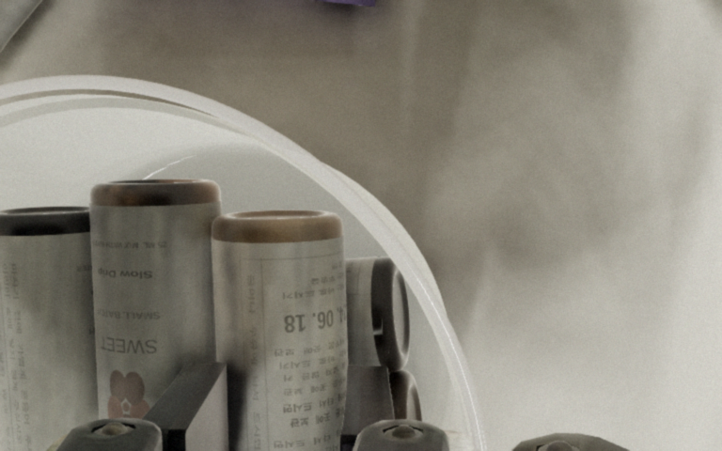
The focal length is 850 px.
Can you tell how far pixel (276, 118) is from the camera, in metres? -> Around 0.190 m
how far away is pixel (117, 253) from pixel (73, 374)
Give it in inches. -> Around 1.0 in
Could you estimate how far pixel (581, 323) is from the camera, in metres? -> Around 0.181 m
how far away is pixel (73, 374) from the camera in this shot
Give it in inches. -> Around 6.2 in
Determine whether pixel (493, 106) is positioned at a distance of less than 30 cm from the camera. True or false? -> True
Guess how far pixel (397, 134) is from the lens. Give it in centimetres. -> Around 18.5 cm
